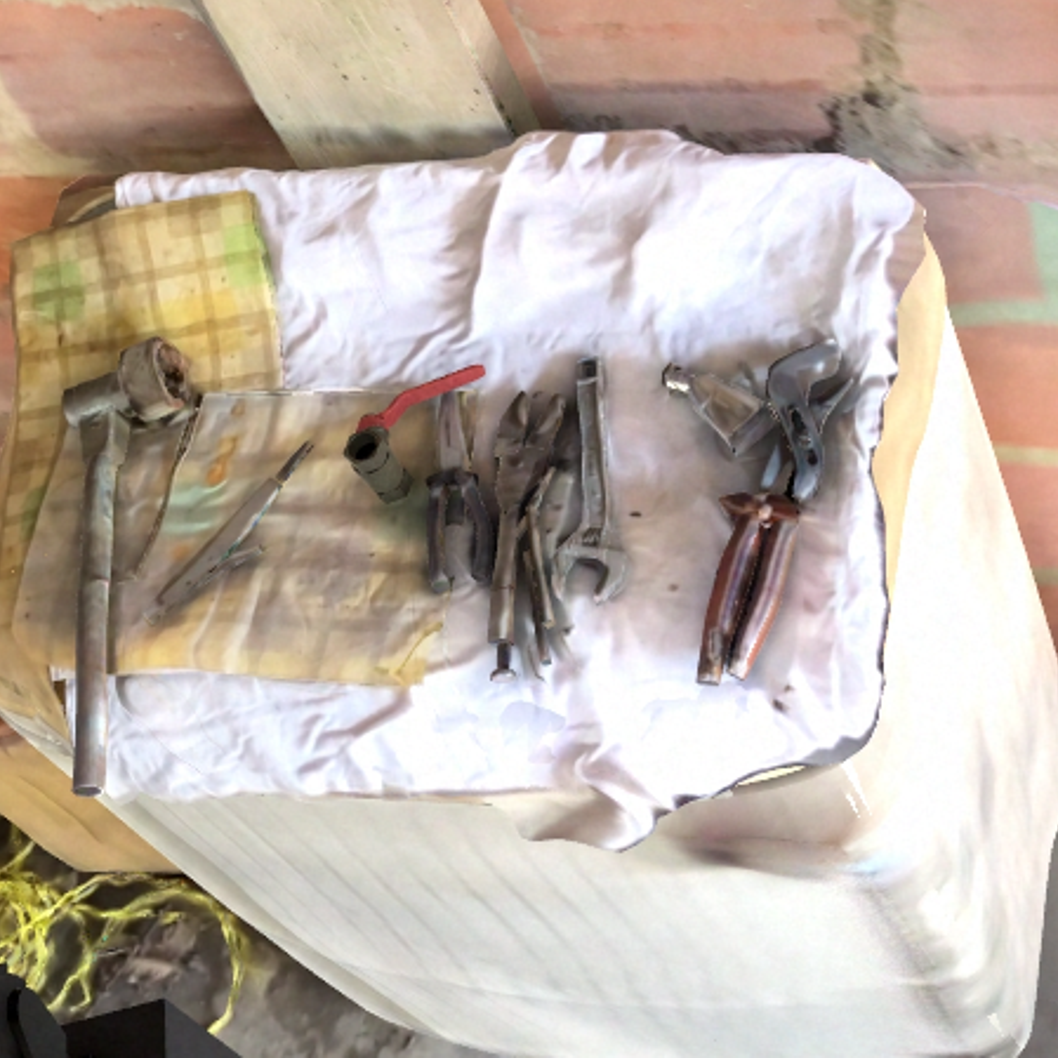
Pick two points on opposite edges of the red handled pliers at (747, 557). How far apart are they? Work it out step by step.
True size ≈ 24.4 cm
Edge pixels: (704, 685), (821, 341)
Apparent size = √((821 - 704)² + (685 - 341)²) = 363 px
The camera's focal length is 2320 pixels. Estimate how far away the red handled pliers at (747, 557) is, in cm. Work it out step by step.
Distance = focal length · true size / apparent size = 2320 · 24.4 / 363 = 155.9 cm
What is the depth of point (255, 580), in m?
1.583
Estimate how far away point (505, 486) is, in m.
1.551
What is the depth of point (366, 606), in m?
1.552
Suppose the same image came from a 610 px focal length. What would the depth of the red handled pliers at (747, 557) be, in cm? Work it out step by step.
Distance = focal length · true size / apparent size = 610 · 24.4 / 363 = 41.0 cm
